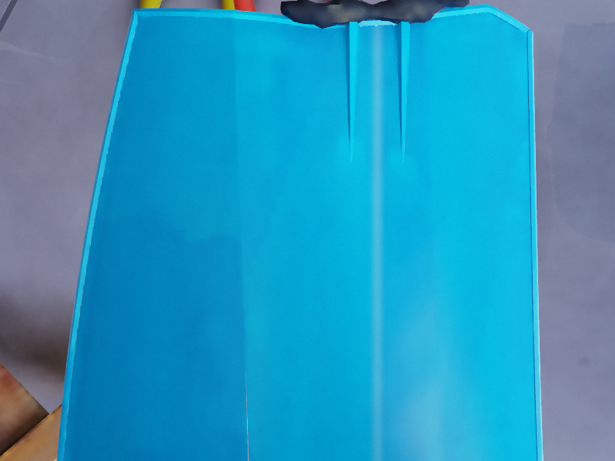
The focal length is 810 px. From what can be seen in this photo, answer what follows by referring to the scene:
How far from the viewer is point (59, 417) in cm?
38.5

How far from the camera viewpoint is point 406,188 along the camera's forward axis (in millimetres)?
93

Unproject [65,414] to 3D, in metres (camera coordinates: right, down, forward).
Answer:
(-0.029, 0.022, 0.098)

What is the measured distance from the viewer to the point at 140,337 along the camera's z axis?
0.308 feet

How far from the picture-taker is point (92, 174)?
426 millimetres

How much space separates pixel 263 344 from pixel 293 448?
1.2 cm

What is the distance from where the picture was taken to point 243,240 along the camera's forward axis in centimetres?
9.1

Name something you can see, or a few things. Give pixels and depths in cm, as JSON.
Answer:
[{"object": "blue plastic fan blade", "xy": [220, 195], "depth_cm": 9.2}]

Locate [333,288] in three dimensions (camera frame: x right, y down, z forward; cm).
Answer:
(0.3, 0.6, 9.0)

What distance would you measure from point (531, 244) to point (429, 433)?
27mm

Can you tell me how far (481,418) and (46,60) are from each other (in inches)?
14.79

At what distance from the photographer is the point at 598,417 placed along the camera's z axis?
35.0 centimetres

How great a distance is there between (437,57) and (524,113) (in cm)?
1.5

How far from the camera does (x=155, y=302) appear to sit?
93 mm

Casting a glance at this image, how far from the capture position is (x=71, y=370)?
3.86 inches
